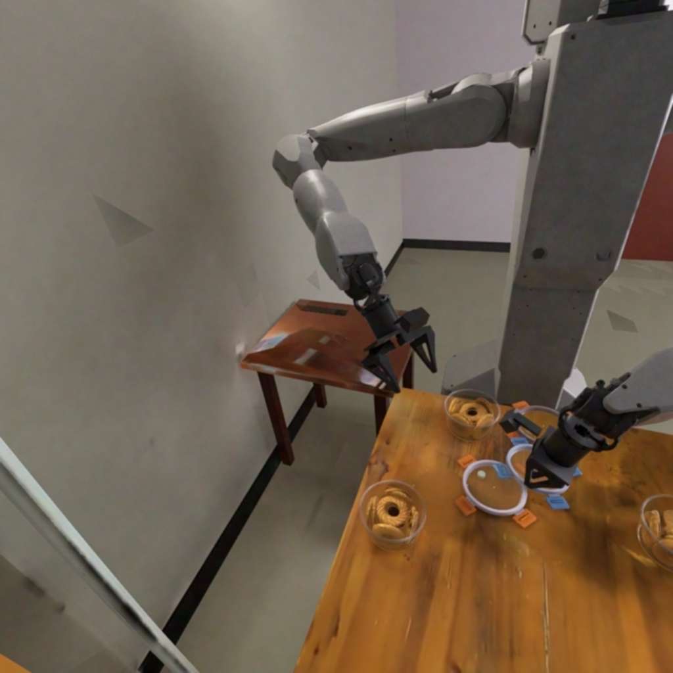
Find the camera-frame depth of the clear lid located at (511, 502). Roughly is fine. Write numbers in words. Twenty-nine inches.
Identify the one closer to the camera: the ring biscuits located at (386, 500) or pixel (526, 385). The ring biscuits located at (386, 500).
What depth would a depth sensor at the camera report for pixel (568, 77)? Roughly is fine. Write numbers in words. Twenty-five inches.
